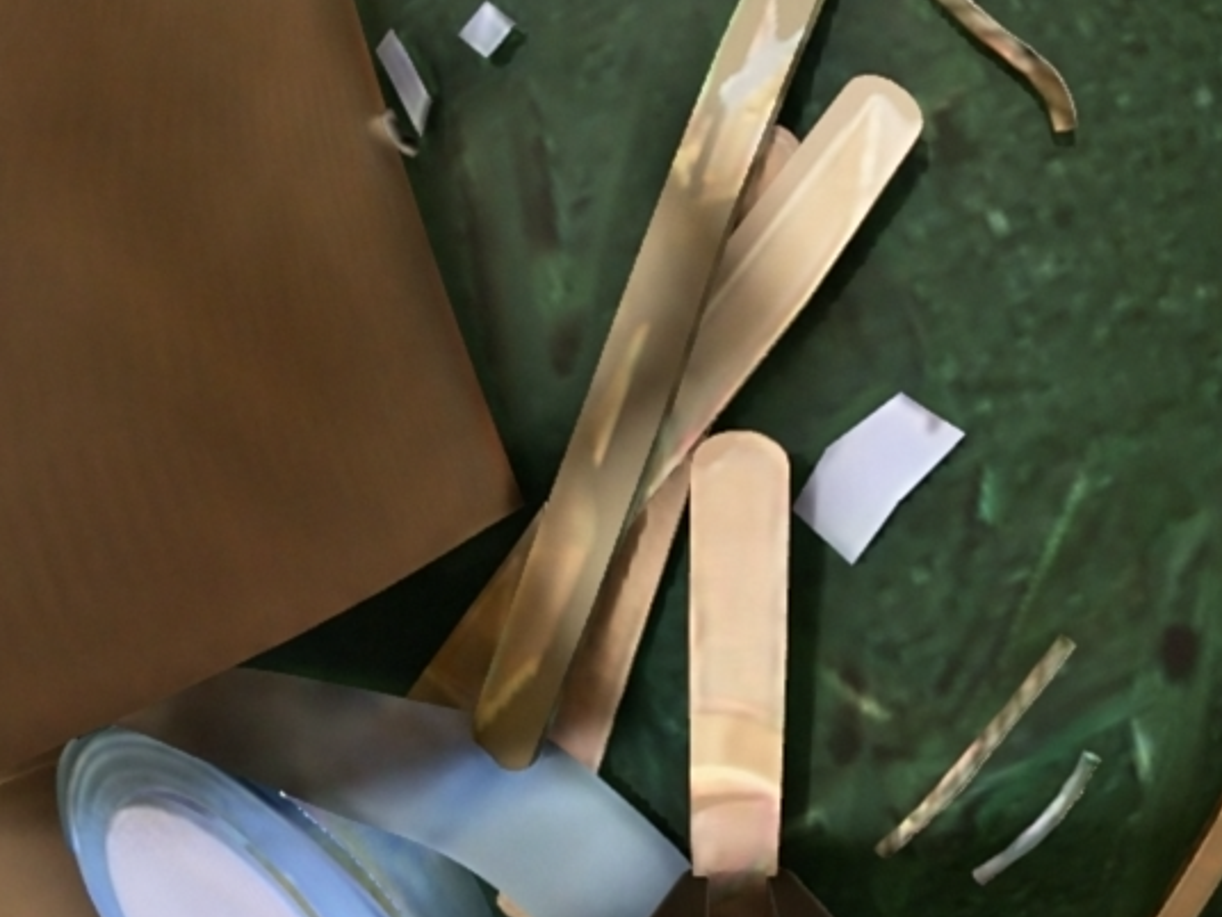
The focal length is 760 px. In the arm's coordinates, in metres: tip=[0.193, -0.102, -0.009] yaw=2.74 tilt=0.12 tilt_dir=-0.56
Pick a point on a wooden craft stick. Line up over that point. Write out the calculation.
Wooden craft stick: pixel (557, 560)
Where the gripper would land: (743, 861)
Offset right in the picture ≈ -0.022 m
Offset up in the picture ≈ 0.046 m
Picture right, in the arm's axes = (cos(yaw), sin(yaw)) = (cos(2.74), sin(2.74)) = (-0.920, 0.391)
Picture up, in the arm's axes = (-sin(yaw), cos(yaw)) = (-0.391, -0.920)
Move = offset right × picture right + offset up × picture up = -0.022 × (-0.920, 0.391) + 0.046 × (-0.391, -0.920) = (0.002, -0.051) m
New position = tip + move = (0.193, -0.102) + (0.002, -0.051) = (0.195, -0.153) m
Length of the move = √(0.002² + (-0.051)²) = 0.051 m
Lined up to begin with (within 0.02 m)? 0.051 ≥ 0.02, so no
